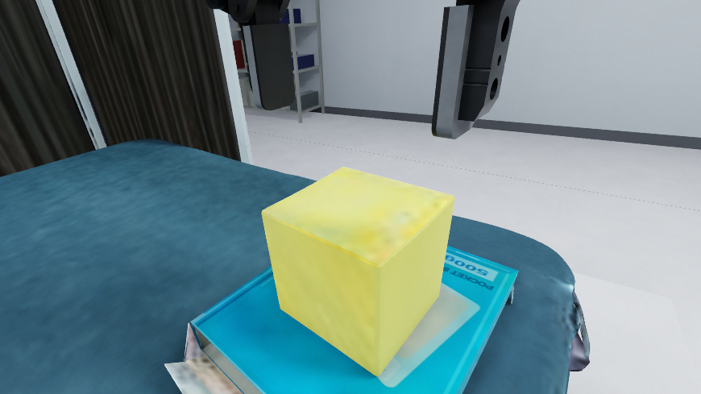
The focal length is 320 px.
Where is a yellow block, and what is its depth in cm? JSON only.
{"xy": [350, 261], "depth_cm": 13.1}
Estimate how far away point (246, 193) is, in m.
0.401
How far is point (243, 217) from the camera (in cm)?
35.1
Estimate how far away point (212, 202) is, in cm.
38.6
